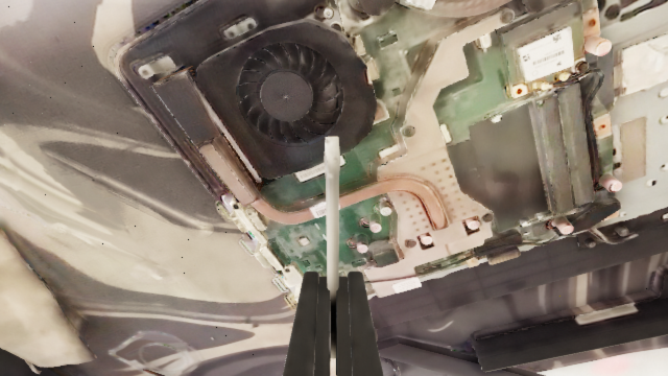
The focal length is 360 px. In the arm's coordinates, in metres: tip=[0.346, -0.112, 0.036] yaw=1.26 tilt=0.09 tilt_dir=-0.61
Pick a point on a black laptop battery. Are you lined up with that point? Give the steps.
Black laptop battery: pixel (573, 330)
Where the gripper would land: (338, 157)
Offset right in the image ≈ 0.161 m
Offset up in the image ≈ -0.133 m
Image right, in the arm's axes = (cos(yaw), sin(yaw)) = (cos(1.26), sin(1.26)) = (0.306, 0.952)
Image up, in the arm's axes = (-sin(yaw), cos(yaw)) = (-0.952, 0.306)
Move = offset right × image right + offset up × image up = 0.161 × (0.306, 0.952) + (-0.133) × (-0.952, 0.306) = (0.176, 0.113) m
Target = tip + move = (0.346, -0.112) + (0.176, 0.113) = (0.522, 0.001) m
Length of the move = √(0.176² + 0.113²) = 0.209 m
Lined up (within 0.02 m)? 0.209 ≥ 0.02, so no
